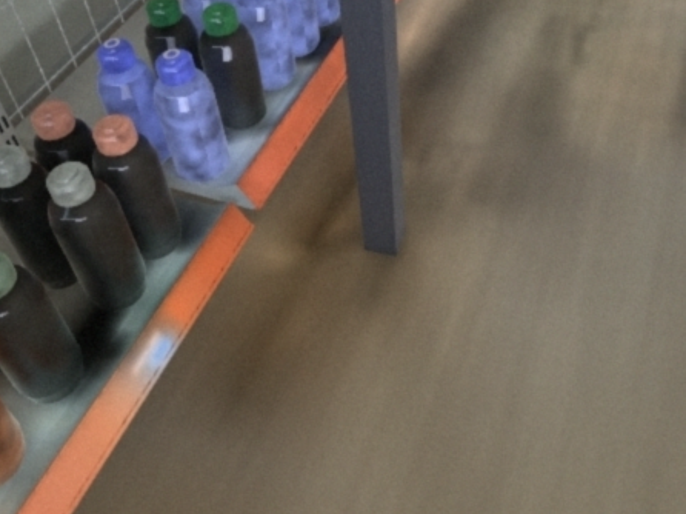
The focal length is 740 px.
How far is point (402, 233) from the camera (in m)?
0.93
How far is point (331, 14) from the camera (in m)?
1.05
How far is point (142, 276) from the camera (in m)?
0.75
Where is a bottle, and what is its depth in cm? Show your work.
Pixel: (180, 120)
Endpoints: (161, 124), (216, 105)
Size in the image = √((216 - 161)² + (124 - 105)²) = 58 px
Real size ≈ 6.3 cm
Distance = focal length × real size / size in the image = 740 × 6.3 / 58 = 80.4 cm
